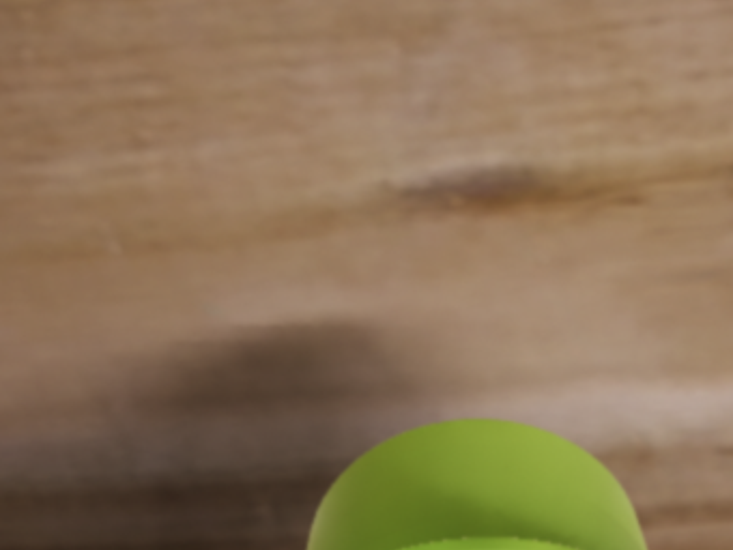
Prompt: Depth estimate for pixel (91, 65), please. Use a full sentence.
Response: Along the camera's viewing axis, pixel (91, 65) is 18.3 cm out.

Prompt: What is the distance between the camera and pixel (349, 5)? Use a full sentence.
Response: In this image, the depth of pixel (349, 5) is roughly 17.8 cm.

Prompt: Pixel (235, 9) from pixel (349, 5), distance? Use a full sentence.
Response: The real-world distance between pixel (235, 9) and pixel (349, 5) is approximately 1.7 cm.

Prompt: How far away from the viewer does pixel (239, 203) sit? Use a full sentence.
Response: The distance between the lens and pixel (239, 203) is 19.2 cm.

